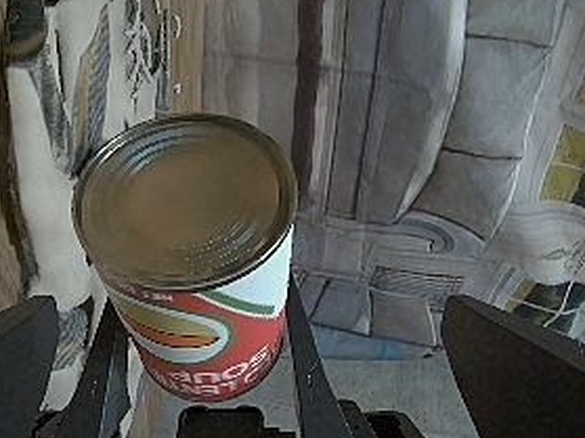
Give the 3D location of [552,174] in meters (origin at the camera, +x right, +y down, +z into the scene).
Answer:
(0.457, -0.079, 0.834)

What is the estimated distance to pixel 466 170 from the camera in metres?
0.816

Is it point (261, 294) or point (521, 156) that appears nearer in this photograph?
point (261, 294)

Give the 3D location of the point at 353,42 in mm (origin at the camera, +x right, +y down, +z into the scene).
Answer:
(92, -251, 716)

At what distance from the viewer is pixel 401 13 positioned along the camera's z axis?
2.163 feet

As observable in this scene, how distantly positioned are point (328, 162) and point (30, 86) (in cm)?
64.4

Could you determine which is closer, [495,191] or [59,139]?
[59,139]

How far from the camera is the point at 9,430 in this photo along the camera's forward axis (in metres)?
0.075

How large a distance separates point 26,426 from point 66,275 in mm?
285

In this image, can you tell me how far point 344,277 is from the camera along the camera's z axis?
3.622 feet

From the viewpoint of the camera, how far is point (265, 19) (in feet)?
2.373

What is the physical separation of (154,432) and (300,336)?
903 mm

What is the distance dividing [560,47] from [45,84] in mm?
704

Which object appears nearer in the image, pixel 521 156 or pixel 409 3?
pixel 409 3

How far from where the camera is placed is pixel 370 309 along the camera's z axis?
1126 mm

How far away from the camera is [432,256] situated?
0.993 m

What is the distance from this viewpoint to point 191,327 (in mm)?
149

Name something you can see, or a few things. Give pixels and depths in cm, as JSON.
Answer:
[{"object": "can", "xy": [189, 212], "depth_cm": 14.6}]
